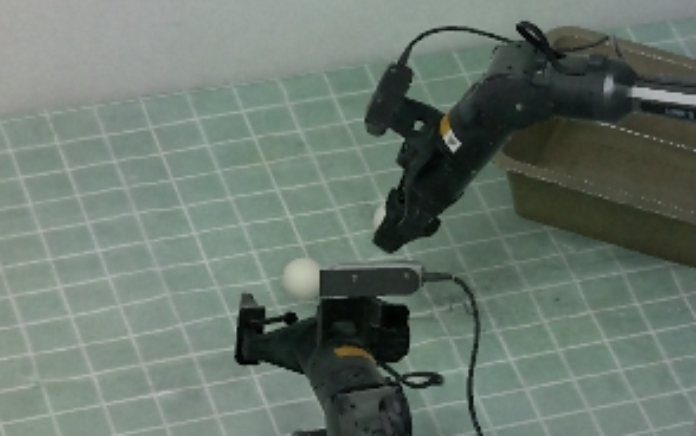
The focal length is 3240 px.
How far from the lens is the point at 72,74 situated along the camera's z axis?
3.235m

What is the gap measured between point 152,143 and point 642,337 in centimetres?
53.3

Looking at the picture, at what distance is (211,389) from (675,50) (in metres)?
0.695

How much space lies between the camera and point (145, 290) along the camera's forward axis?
10.076ft

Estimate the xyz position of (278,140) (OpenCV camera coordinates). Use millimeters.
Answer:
(-70, -77, 3239)

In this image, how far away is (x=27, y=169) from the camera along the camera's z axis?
3.188m

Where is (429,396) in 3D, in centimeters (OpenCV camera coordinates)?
(7.5, 16.5, 299.3)

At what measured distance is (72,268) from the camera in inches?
121.60

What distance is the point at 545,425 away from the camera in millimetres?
2974

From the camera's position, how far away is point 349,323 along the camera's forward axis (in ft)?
8.994

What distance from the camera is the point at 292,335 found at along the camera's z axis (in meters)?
2.772

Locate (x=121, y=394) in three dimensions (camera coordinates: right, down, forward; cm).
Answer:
(-20.6, 16.1, 297.2)

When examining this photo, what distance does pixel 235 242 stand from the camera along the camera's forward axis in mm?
3128

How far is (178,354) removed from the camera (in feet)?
9.884

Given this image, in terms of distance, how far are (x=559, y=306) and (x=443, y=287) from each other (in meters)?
0.112

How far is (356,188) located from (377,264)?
0.468 meters
